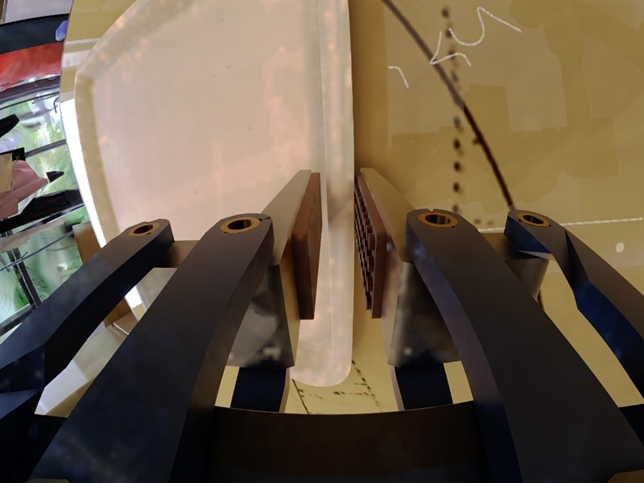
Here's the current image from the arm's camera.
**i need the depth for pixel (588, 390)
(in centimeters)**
1.2 cm

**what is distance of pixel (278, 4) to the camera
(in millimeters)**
86 mm

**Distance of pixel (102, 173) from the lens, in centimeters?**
23.4 cm

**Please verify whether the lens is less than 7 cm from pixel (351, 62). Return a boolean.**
false

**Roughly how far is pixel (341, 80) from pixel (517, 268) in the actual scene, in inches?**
2.7 in

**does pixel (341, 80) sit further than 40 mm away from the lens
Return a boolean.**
true

